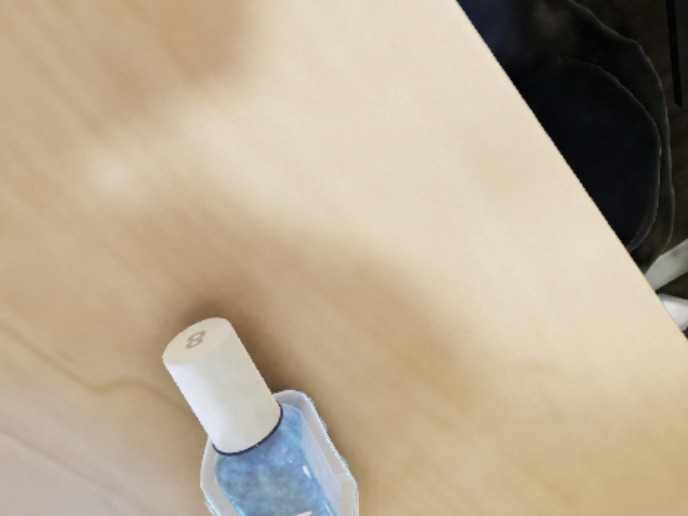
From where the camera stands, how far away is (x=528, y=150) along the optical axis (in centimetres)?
17.0

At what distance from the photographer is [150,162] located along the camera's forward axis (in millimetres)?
172

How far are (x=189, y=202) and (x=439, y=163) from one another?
0.059m

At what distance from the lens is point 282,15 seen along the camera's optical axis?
15.6 cm

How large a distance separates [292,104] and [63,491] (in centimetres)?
13.1

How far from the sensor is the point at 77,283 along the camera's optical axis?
0.612 ft

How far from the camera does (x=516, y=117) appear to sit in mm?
166

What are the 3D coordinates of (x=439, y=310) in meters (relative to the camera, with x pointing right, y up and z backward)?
(0.024, -0.013, -0.190)

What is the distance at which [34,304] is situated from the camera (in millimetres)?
189

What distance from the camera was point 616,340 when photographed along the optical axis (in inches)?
7.63

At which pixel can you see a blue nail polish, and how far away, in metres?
(292, 484), 0.179 metres

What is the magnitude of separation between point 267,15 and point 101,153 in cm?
4.9

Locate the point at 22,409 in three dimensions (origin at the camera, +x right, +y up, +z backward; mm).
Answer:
(-84, -40, -204)

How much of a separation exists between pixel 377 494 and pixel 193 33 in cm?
13.6

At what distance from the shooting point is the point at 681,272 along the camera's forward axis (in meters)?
1.030
